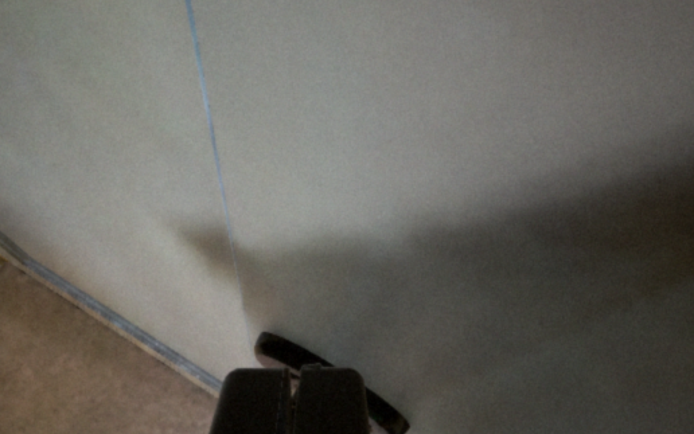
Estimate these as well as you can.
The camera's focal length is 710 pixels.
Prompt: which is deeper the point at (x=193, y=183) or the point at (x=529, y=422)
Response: The point at (x=193, y=183)

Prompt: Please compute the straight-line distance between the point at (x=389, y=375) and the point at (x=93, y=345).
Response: 103.3 cm

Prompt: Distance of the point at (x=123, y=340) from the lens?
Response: 114.6 cm

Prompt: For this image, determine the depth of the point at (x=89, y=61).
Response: 16.2 cm

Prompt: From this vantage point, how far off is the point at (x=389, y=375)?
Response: 21.0 cm

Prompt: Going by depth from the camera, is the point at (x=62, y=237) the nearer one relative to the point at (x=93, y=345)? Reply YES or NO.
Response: YES

